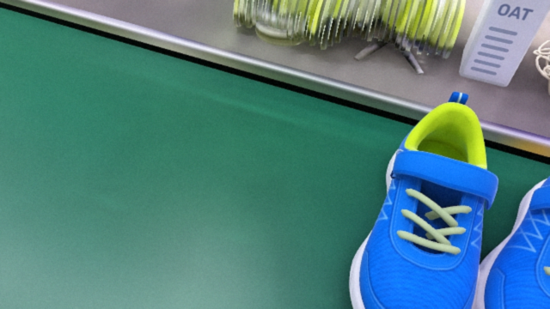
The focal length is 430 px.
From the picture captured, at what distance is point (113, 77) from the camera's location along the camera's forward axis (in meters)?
0.408

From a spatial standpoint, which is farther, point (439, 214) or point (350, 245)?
point (350, 245)

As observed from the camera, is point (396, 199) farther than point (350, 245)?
No

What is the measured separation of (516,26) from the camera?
333mm

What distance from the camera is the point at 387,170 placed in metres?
0.331

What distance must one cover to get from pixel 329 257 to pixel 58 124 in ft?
0.830

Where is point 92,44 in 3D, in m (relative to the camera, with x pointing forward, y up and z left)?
(0.442, 0.114, 0.188)

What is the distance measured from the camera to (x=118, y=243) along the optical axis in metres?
0.294

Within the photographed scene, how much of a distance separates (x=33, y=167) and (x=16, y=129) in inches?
2.00

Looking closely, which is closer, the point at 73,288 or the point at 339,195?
the point at 73,288

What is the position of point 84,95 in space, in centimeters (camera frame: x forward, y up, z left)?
(39.1, 5.4, 17.3)

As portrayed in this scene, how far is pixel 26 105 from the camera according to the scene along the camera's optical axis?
38.1cm

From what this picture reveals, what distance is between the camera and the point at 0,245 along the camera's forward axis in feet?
0.954

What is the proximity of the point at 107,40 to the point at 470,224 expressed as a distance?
15.09 inches

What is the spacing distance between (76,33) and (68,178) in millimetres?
200

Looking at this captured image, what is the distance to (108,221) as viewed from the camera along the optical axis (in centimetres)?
30.5

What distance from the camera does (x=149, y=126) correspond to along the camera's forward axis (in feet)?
1.205
